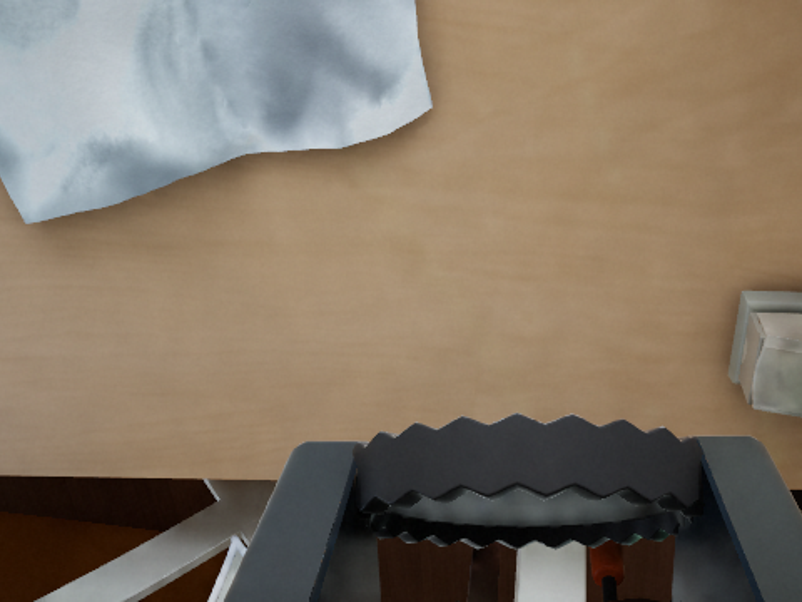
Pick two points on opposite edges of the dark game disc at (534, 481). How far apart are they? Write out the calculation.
Physical size: about 2.8 cm
Opposite edges: (356, 481), (701, 481)
Size in pixels = 701 - 356 = 345 px
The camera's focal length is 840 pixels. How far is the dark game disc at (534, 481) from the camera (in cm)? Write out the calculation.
Distance from the camera = focal length * physical size / size in pixels = 840 * 2.8 / 345 = 6.8 cm
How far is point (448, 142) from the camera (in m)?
0.286
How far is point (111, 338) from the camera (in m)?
0.331
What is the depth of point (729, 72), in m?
0.270
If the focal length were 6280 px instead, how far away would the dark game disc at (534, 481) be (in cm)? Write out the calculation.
Distance from the camera = focal length * physical size / size in pixels = 6280 * 2.8 / 345 = 51.0 cm
